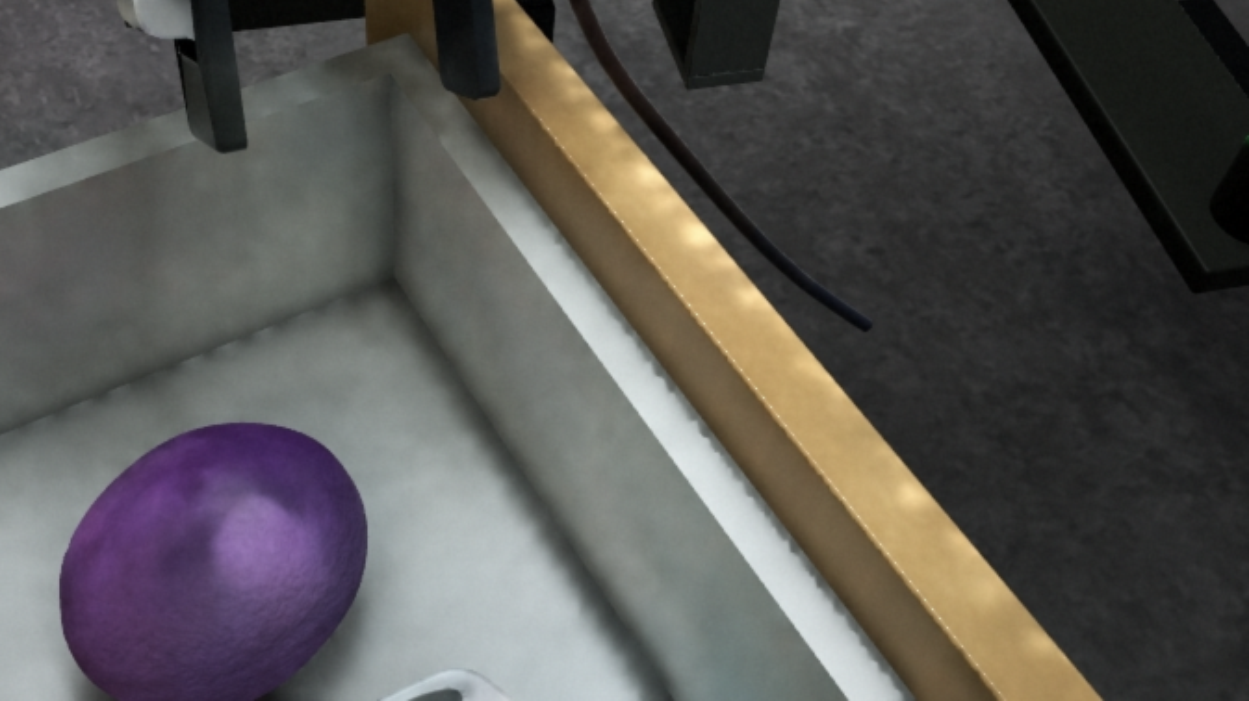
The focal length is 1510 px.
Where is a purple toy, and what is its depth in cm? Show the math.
Pixel: (249, 510)
Endpoints: (63, 561), (365, 561)
Apparent size = 365 - 63 = 302 px
Physical size ≈ 7.5 cm
Distance = focal length · physical size / apparent size = 1510 · 7.5 / 302 = 37.5 cm
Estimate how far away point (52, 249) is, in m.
0.414
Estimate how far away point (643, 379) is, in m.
0.371
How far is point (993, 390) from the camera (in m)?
1.384
